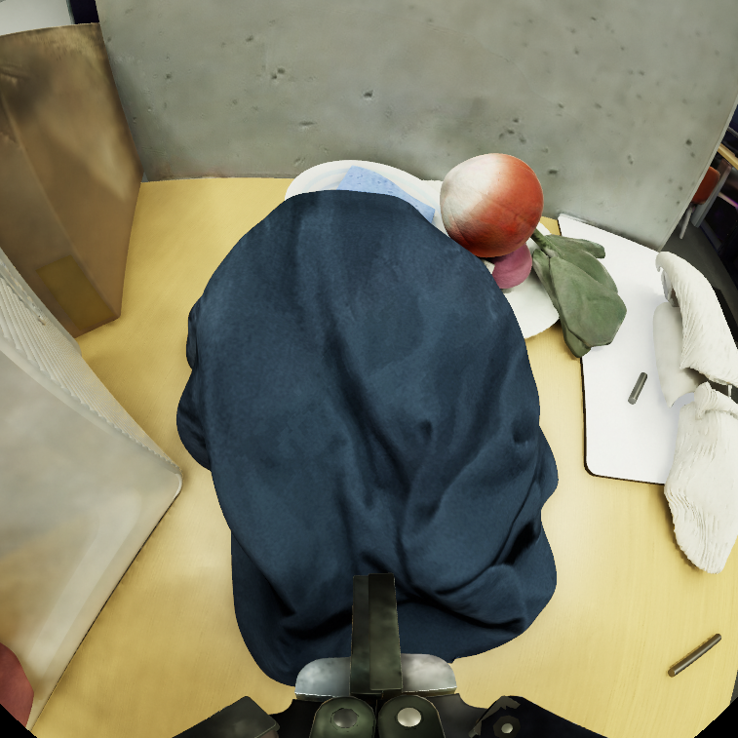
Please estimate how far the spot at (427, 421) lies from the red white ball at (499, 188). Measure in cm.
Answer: about 16.2cm
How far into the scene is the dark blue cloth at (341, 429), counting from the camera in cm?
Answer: about 16.4cm
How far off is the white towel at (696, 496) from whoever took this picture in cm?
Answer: about 15.3cm
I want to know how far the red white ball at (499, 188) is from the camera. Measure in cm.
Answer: about 20.0cm
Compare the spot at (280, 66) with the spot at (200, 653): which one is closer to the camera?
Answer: the spot at (200, 653)
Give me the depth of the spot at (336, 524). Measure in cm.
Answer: about 15.6cm
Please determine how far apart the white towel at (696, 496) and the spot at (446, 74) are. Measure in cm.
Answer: about 40.1cm
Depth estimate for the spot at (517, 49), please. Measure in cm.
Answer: about 19.9cm
